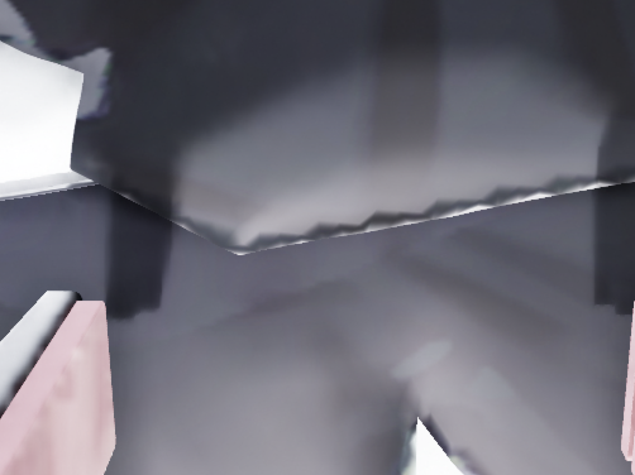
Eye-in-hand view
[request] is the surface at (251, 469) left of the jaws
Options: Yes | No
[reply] Yes
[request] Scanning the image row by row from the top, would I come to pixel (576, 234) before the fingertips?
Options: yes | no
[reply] yes
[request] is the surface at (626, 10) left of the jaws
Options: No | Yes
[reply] No
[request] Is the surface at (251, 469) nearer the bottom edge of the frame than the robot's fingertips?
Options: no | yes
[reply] yes
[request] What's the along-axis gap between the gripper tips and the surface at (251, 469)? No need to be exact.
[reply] 1 cm
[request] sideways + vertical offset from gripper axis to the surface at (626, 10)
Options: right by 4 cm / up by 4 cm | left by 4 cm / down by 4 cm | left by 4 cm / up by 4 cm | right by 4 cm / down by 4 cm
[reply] right by 4 cm / up by 4 cm
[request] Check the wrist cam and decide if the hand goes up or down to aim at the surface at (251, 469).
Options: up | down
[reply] down
